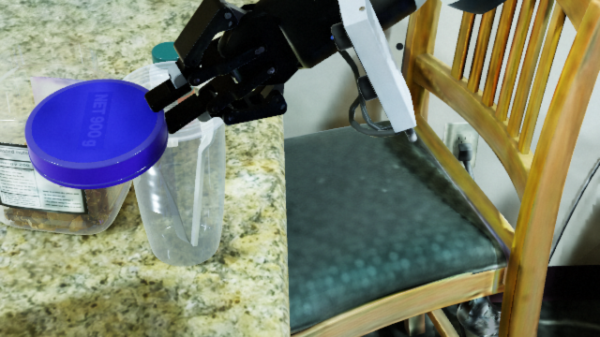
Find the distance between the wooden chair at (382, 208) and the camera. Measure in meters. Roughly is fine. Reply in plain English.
That's 1.6 m.

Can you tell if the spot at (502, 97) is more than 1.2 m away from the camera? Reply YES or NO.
YES.

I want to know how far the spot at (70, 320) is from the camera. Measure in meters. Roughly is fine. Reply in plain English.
1.0 m, roughly.

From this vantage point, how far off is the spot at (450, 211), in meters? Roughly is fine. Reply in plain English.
1.6 m.

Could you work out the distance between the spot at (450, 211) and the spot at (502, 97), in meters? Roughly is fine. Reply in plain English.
Straight line: 0.2 m.

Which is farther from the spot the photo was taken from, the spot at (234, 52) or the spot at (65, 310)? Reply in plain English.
The spot at (65, 310) is further away.

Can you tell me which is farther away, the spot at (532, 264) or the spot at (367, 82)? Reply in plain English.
That's the spot at (532, 264).

